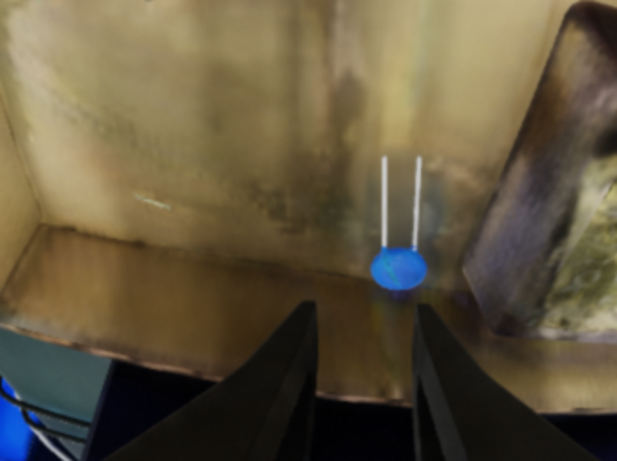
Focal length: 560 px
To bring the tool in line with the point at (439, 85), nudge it right.
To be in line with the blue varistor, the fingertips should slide 6 mm right.
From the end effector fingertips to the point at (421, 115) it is 45 mm.
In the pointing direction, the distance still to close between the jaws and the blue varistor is 19 mm.
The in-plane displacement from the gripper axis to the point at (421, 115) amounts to 11 mm right and 42 mm up.
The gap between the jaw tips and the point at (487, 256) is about 31 mm.
